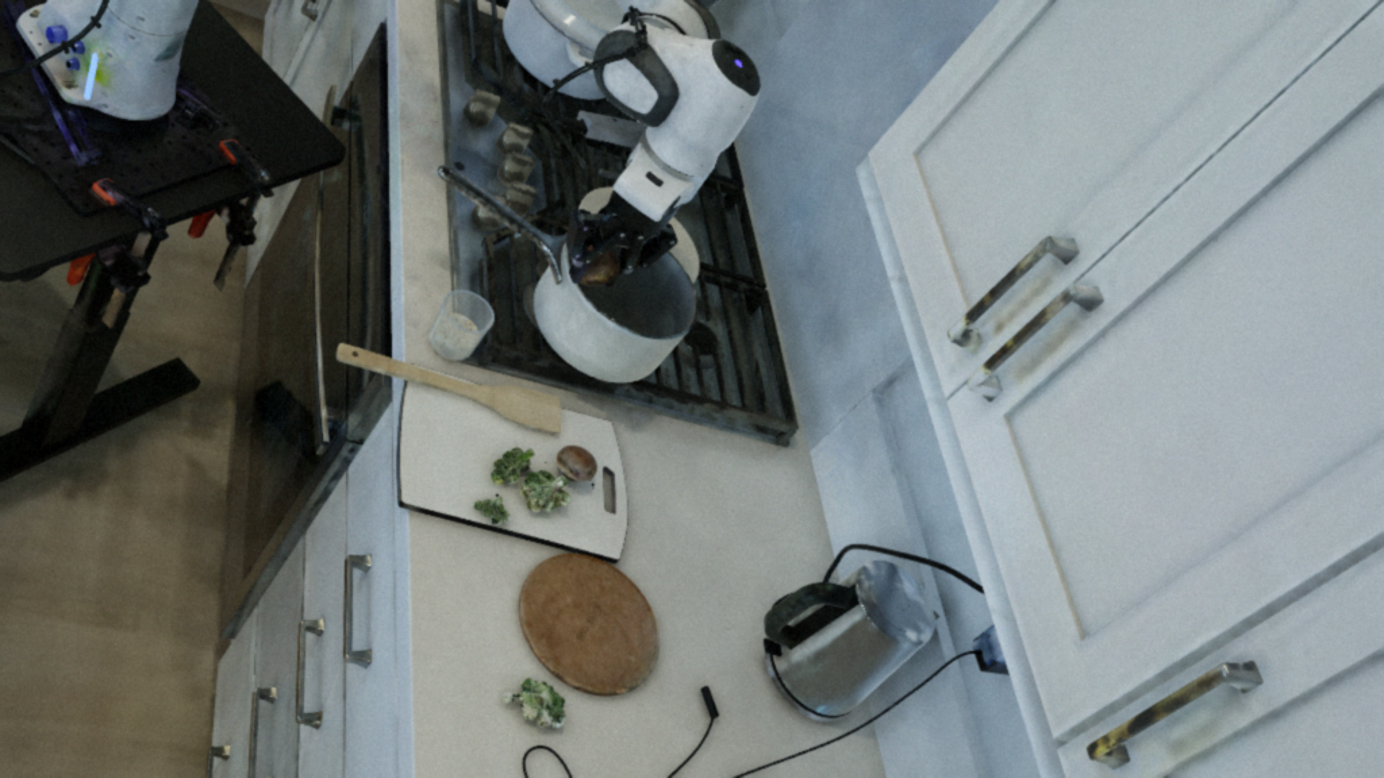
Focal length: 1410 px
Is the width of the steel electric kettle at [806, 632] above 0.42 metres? no
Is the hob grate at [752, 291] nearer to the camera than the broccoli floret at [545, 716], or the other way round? the broccoli floret
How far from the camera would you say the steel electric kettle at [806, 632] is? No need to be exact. 1.7 metres
